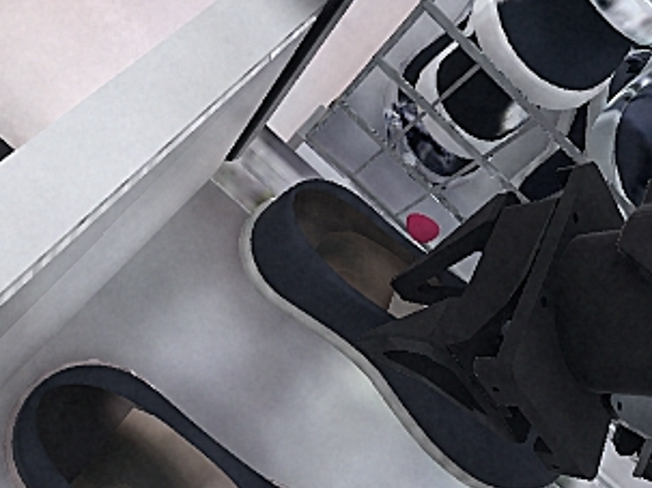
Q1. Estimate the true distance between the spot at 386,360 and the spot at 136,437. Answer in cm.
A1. ~11.9 cm

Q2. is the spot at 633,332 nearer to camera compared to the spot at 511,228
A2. Yes

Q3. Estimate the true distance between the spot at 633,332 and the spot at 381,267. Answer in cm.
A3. ~15.6 cm

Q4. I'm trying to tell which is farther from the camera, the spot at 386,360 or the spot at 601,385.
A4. The spot at 386,360

